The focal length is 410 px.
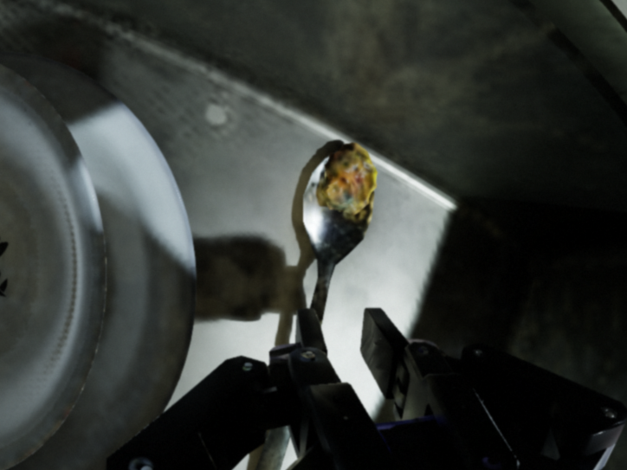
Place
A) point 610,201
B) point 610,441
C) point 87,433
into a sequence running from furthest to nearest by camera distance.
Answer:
point 610,201
point 87,433
point 610,441

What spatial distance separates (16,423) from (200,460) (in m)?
0.077

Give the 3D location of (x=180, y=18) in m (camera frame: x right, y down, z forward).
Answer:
(-0.058, -0.099, 0.164)

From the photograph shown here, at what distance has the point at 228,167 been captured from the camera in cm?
19.3

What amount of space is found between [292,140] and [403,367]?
126 mm

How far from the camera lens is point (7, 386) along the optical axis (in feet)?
0.404

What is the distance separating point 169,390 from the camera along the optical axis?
13.2 cm

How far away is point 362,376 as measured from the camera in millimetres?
210

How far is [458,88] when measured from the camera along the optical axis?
15.0cm

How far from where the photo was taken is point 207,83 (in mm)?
192

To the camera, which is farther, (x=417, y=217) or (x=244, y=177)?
(x=417, y=217)

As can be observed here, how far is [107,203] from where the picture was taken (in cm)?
15.4

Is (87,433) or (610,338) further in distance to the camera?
(610,338)

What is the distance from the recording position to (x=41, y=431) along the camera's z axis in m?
0.094

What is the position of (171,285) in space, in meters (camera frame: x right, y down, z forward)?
(-0.050, 0.018, 0.138)

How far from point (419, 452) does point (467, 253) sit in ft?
0.571

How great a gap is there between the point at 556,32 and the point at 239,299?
16.9 cm
